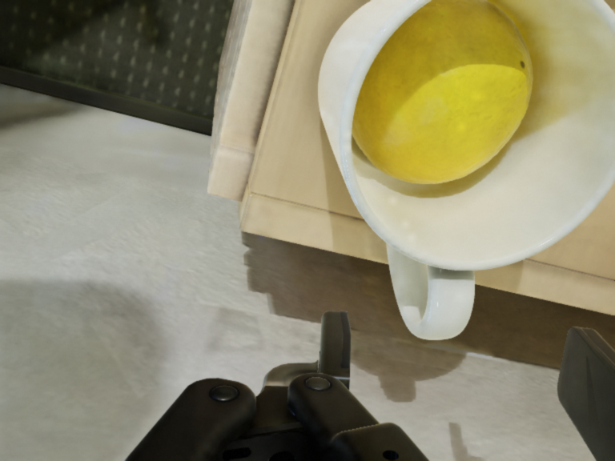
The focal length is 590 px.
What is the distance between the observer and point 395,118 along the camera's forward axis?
205 millimetres

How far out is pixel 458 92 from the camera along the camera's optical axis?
7.69 inches

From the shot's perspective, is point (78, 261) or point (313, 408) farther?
point (78, 261)

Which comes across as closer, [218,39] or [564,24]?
[564,24]

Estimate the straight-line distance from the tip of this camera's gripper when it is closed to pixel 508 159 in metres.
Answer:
0.098

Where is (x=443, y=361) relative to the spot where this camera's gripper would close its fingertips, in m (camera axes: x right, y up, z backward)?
(0.059, -0.064, -0.263)

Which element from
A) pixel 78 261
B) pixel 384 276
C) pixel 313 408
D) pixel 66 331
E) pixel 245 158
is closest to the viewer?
pixel 313 408

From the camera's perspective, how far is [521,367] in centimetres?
45.6

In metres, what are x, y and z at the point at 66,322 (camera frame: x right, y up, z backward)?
(-0.141, -0.054, -0.343)

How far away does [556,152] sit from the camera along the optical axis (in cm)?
21.1

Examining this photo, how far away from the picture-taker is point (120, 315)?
1.198 feet

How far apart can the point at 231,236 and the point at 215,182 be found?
251 mm

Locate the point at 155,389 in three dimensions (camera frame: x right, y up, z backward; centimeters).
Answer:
(-8.0, -8.4, -31.0)

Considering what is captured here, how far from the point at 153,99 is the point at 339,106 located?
841 mm

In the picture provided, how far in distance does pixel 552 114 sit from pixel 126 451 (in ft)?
0.749

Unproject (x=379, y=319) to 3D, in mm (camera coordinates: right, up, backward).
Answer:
(56, -70, -463)

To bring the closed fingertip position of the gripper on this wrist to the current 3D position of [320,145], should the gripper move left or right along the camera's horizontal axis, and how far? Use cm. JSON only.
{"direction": "left", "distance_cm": 3.4}

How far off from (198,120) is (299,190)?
2.300 feet

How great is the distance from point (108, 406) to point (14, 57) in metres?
0.791

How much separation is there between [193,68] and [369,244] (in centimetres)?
73.9

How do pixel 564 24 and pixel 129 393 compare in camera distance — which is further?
pixel 129 393

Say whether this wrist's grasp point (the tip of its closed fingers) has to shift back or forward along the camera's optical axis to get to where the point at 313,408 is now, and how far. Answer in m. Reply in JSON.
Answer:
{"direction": "back", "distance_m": 0.058}

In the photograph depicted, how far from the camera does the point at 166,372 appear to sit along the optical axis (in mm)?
326

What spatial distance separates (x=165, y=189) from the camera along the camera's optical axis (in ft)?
1.978

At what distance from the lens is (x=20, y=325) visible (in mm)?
328

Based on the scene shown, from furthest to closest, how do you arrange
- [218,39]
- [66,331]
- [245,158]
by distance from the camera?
[218,39] > [66,331] > [245,158]

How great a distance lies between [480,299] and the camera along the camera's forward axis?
0.566 meters
